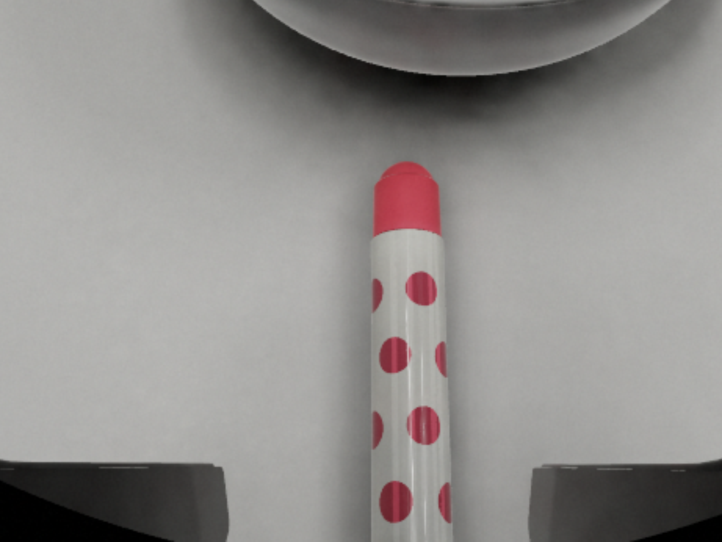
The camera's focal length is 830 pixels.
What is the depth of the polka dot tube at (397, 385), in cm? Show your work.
Physical size: about 1.7 cm
Edge pixels: (371, 385), (447, 385)
Size in pixels = 447 - 371 = 76 px
Depth = focal length * physical size / size in pixels = 830 * 1.7 / 76 = 18.6 cm
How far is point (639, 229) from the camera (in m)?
0.217
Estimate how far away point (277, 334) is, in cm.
20.4
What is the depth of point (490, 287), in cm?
21.0
